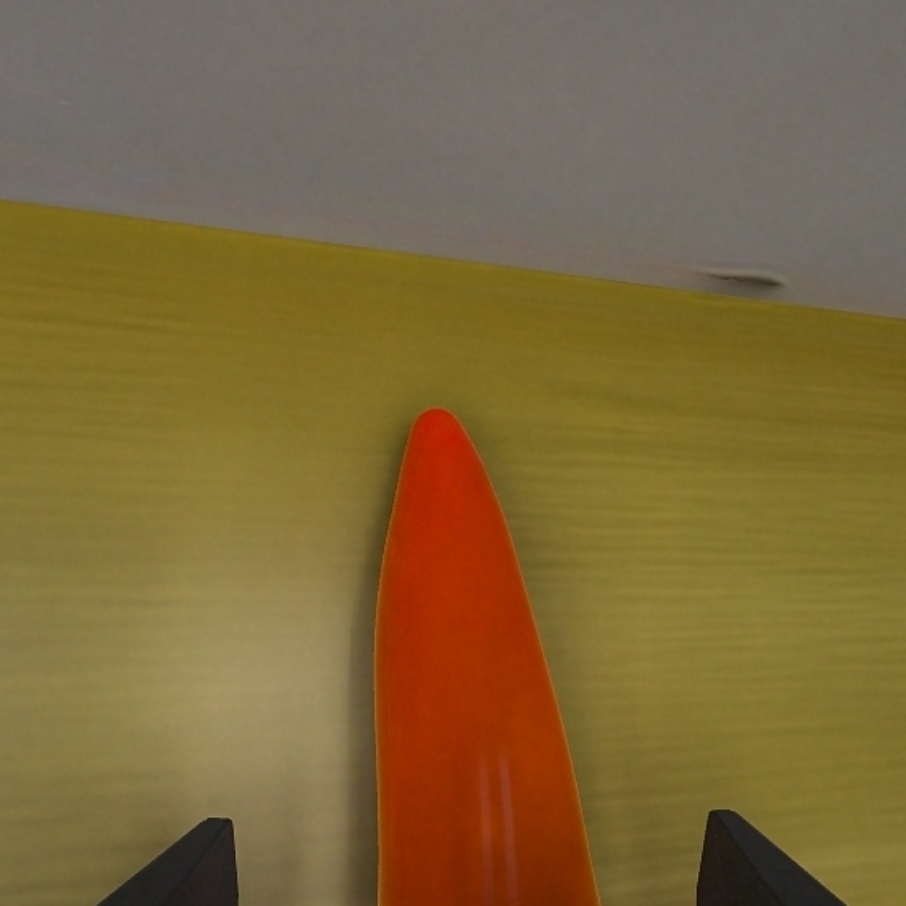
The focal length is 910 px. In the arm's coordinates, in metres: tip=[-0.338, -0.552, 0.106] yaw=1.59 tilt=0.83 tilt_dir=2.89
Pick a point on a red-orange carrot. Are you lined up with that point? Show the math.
Red-orange carrot: at (452, 766)
Where the gripper would land if it went straight down: (424, 857)
Error right in the image ~ 0.002 m
Error up in the image ~ 0.012 m
Image right, in the arm's axes = (cos(yaw), sin(yaw)) = (cos(1.59), sin(1.59)) = (-0.019, 1.000)
Image up, in the arm's axes = (-sin(yaw), cos(yaw)) = (-1.000, -0.019)
Move = error right * image right + error up * image up = 0.002 * (-0.019, 1.000) + 0.012 * (-1.000, -0.019) = (-0.012, 0.002) m
New position = tip + move = (-0.338, -0.552) + (-0.012, 0.002) = (-0.350, -0.550) m
Distance to move = sqrt((-0.012)**2 + 0.002**2) = 0.012 m
Lined up (within 0.02 m)? 0.012 < 0.02, so yes
